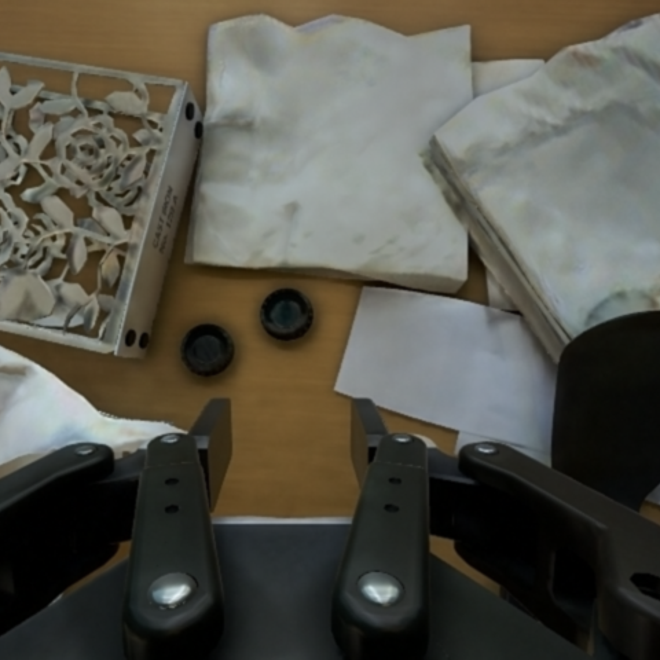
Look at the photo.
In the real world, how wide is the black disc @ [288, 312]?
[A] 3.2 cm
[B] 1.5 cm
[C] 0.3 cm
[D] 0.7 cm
[A]
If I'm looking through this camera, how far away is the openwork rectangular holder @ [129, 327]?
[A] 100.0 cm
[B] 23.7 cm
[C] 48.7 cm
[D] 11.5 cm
[B]
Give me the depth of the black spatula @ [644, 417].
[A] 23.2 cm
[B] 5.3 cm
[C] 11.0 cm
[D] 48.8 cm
[A]
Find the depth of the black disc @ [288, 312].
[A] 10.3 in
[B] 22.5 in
[A]
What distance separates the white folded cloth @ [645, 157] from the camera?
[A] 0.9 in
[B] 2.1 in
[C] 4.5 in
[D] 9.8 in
[D]
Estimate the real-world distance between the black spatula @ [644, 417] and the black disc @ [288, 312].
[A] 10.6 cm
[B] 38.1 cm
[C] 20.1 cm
[C]
